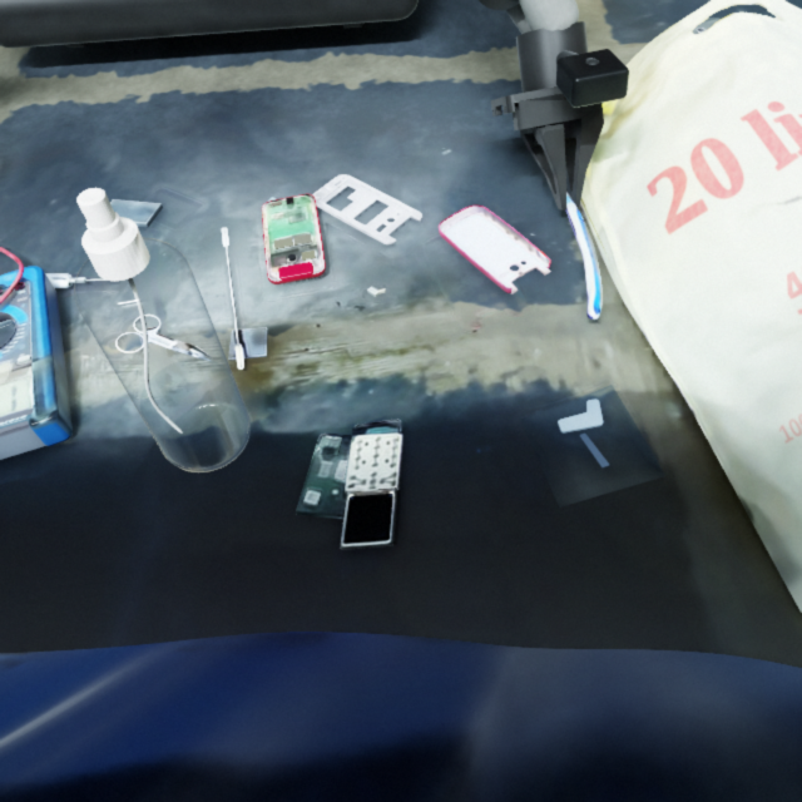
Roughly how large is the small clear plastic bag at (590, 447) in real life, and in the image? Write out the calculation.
Physical size ≈ 7.7 cm
Endpoints: (541, 466), (638, 430)
Size in the image = √((638 - 541)² + (466 - 430)²) = 103 px
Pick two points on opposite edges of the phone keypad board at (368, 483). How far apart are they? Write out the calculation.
Physical size ≈ 3.9 cm
Endpoints: (345, 482), (399, 486)
Size in the image = √((399 - 345)² + (486 - 482)²) = 54 px
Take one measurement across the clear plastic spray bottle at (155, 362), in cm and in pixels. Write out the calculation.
Physical size ≈ 6.6 cm
Endpoints: (119, 378), (218, 337)
Size in the image = √((218 - 119)² + (378 - 337)²) = 107 px
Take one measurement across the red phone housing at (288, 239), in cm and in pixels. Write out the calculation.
Physical size ≈ 5.2 cm
Endpoints: (264, 243), (321, 235)
Size in the image = √((321 - 264)² + (243 - 235)²) = 58 px
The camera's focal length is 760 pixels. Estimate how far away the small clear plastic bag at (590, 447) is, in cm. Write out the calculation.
Depth = focal length × physical size / size in the image = 760 × 7.7 / 103 = 56.8 cm
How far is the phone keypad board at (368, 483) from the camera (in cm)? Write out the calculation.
Depth = focal length × physical size / size in the image = 760 × 3.9 / 54 = 54.9 cm
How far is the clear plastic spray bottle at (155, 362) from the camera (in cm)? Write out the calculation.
Depth = focal length × physical size / size in the image = 760 × 6.6 / 107 = 46.9 cm
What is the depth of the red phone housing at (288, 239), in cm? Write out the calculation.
Depth = focal length × physical size / size in the image = 760 × 5.2 / 58 = 68.1 cm
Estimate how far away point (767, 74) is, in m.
0.604
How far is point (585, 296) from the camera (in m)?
0.635
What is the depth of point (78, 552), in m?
0.530
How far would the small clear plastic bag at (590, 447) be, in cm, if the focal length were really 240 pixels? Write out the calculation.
Depth = focal length × physical size / size in the image = 240 × 7.7 / 103 = 17.9 cm
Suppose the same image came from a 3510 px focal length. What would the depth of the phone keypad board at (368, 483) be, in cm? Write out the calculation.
Depth = focal length × physical size / size in the image = 3510 × 3.9 / 54 = 253.5 cm
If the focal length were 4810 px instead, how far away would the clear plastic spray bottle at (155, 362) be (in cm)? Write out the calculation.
Depth = focal length × physical size / size in the image = 4810 × 6.6 / 107 = 296.7 cm
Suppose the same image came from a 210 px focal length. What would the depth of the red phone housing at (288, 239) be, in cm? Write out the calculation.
Depth = focal length × physical size / size in the image = 210 × 5.2 / 58 = 18.8 cm
